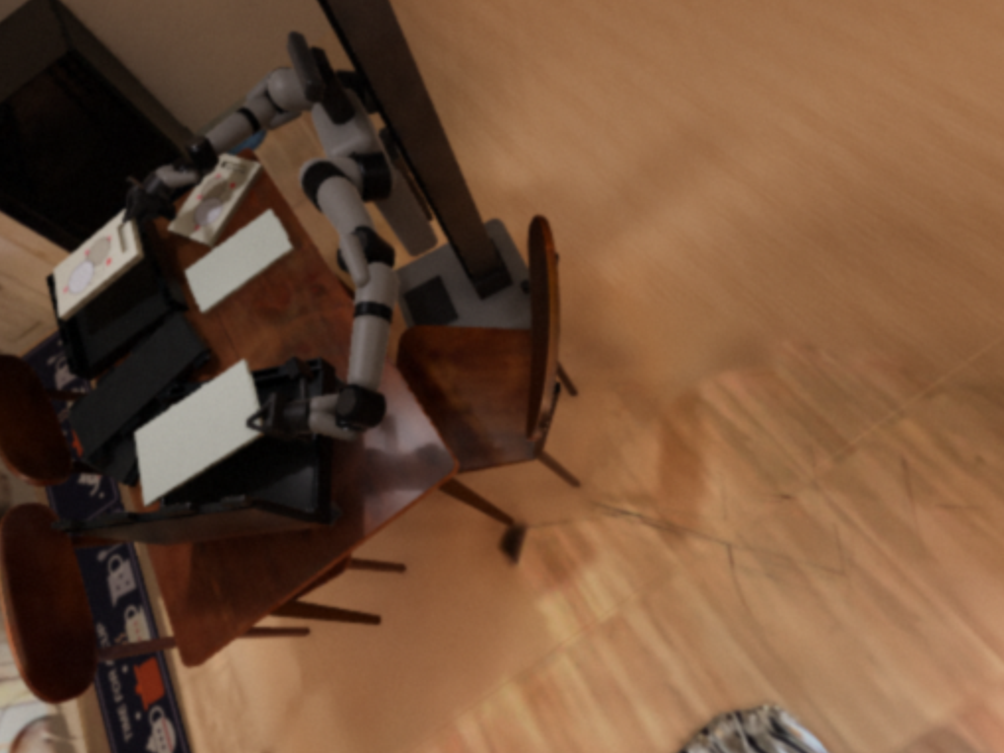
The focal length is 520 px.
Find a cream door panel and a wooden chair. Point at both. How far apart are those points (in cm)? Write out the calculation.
Cream door panel: at (196, 225), depth ≈ 141.9 cm
Wooden chair: at (472, 371), depth ≈ 140.1 cm
Difference in the image plane ≈ 85.8 cm
Depth difference = 141.9 − 140.1 = 1.8 cm
Distance = √(difference in the image plane² + depth difference²) = √(85.8² + 1.8²) = 85.8 cm
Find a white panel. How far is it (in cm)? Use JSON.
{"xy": [188, 428], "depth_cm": 98.0}
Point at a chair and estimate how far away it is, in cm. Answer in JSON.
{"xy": [52, 610], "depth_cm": 108.1}
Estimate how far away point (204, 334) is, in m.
1.30
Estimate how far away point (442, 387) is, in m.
1.41
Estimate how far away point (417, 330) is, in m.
1.49
